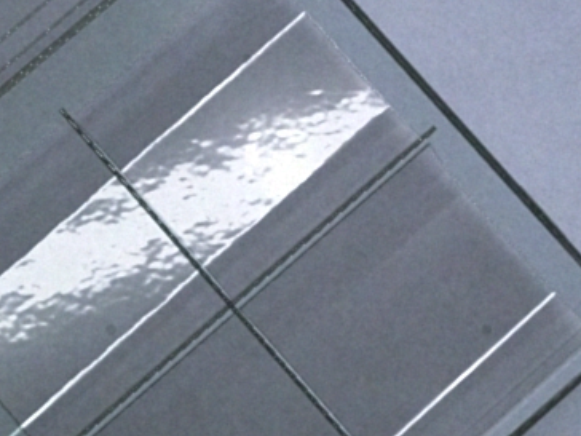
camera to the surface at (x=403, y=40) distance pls Approximately 27.5 cm.
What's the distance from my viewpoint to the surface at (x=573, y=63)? Approximately 27.2 cm.
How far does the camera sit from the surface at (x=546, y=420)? Approximately 26.2 cm.
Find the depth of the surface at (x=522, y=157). Approximately 27.0 cm.
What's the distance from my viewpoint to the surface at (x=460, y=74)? Approximately 27.3 cm.
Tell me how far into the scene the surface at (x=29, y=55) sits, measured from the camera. Approximately 28.0 cm.
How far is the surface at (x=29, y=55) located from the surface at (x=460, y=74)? Approximately 10.5 cm.
